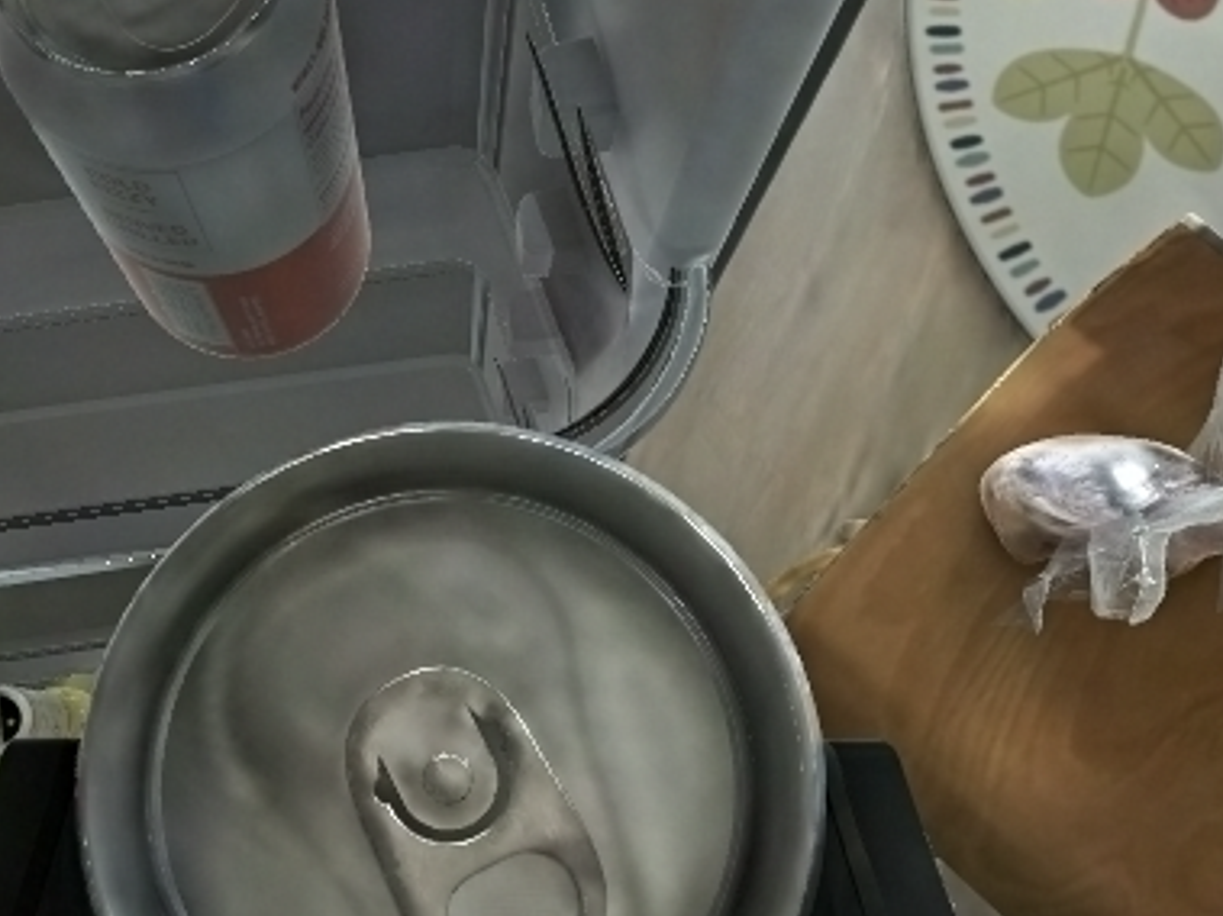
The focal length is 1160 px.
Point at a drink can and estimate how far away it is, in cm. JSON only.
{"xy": [463, 866], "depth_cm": 8.6}
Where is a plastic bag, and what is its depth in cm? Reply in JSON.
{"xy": [1137, 533], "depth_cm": 57.5}
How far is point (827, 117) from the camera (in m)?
1.51
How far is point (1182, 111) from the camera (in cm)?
150.2
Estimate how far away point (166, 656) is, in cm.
9.3
